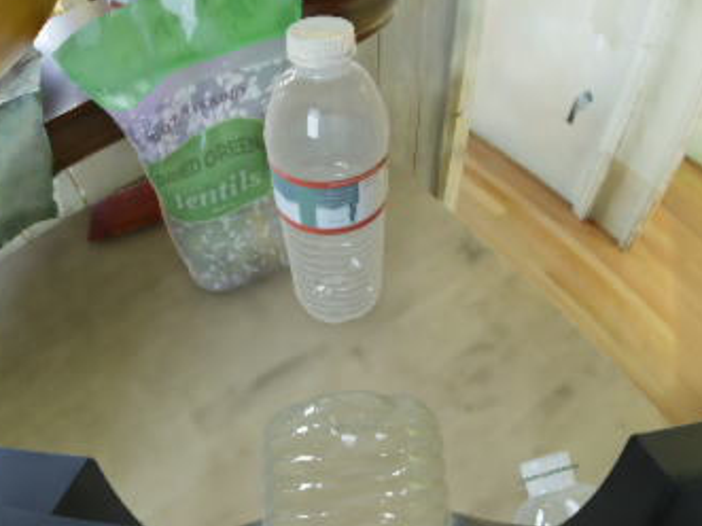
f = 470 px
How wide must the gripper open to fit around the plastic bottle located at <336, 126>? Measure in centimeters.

5.7 cm

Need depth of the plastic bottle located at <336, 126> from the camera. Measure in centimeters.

19.0 cm

